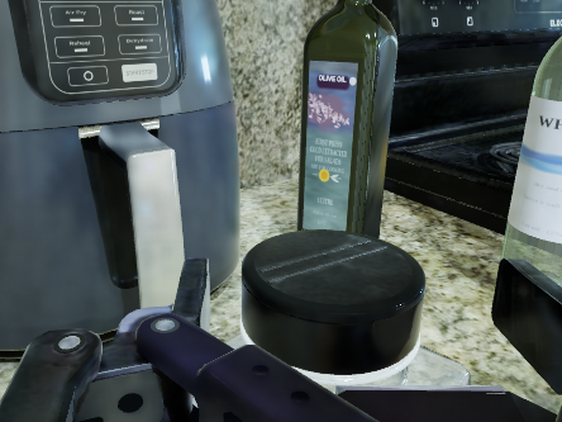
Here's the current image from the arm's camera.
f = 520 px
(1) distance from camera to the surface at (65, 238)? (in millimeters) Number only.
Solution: 325
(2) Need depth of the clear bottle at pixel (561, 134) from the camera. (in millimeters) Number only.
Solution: 389
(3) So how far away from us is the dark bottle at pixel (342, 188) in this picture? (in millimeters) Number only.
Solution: 507
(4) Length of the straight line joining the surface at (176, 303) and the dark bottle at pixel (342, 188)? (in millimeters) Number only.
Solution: 396
